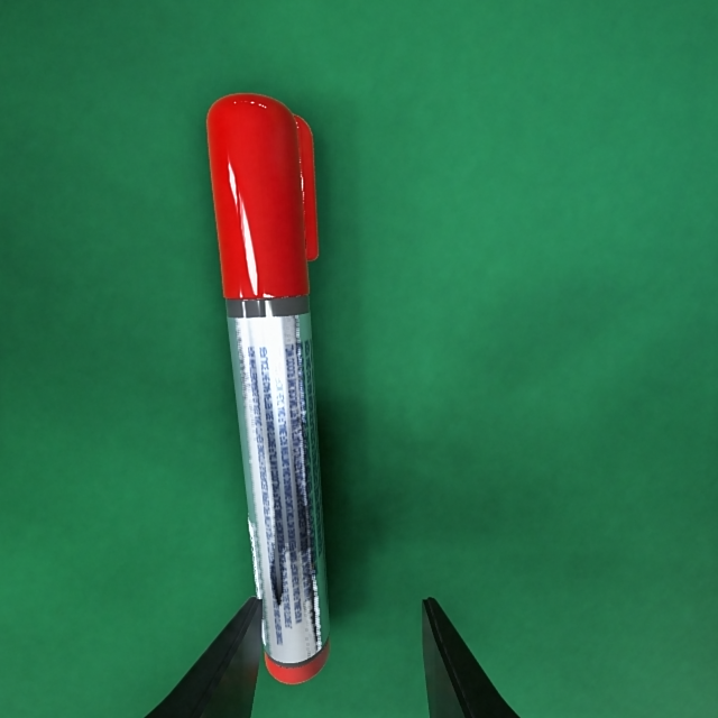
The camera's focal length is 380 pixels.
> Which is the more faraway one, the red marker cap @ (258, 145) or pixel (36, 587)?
pixel (36, 587)
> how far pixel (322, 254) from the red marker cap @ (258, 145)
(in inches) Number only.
1.0
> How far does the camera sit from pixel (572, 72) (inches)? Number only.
3.2
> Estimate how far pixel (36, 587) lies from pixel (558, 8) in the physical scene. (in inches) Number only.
7.3
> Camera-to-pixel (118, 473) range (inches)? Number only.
3.8
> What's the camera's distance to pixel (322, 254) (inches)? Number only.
3.4
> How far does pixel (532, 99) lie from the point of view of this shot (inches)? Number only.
3.2
